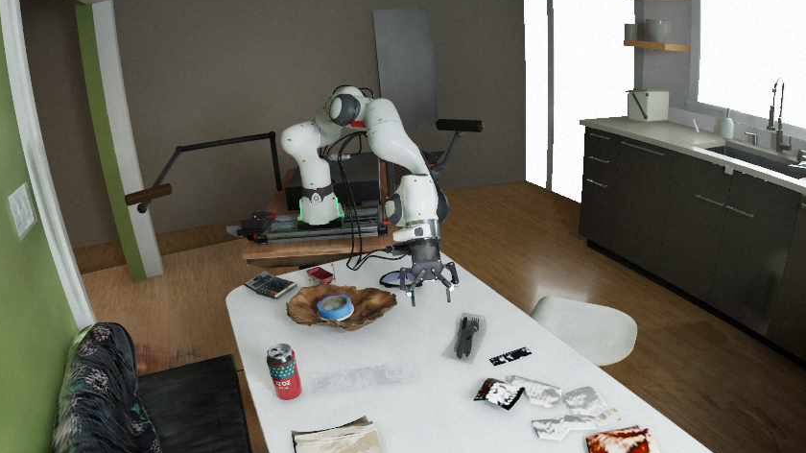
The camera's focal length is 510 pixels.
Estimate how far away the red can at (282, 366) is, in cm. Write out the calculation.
Real size ≈ 13.2 cm
Edges: (277, 343), (291, 400)
Size in the image = √((291 - 277)² + (400 - 343)²) = 59 px
Depth = focal length × real size / size in the image = 510 × 13.2 / 59 = 114.1 cm
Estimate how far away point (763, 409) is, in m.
1.80
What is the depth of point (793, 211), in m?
1.87
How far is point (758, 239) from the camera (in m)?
2.09
